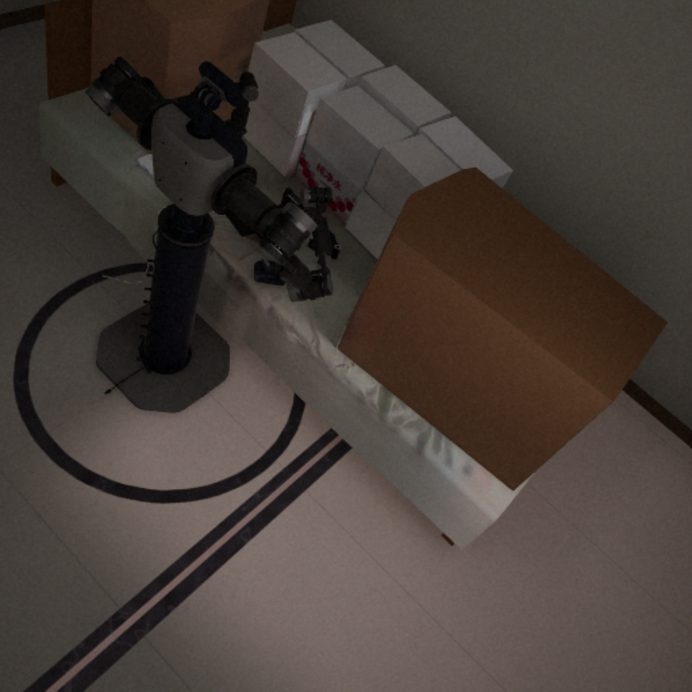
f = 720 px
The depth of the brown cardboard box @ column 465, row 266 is 2.2 m.
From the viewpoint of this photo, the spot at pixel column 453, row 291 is 2.2 m away.
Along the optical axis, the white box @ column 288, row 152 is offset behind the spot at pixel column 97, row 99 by 0.8 m.
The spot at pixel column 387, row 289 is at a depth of 2.4 m.
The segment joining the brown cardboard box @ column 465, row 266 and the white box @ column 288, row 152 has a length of 1.2 m.
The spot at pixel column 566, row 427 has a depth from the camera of 2.2 m.
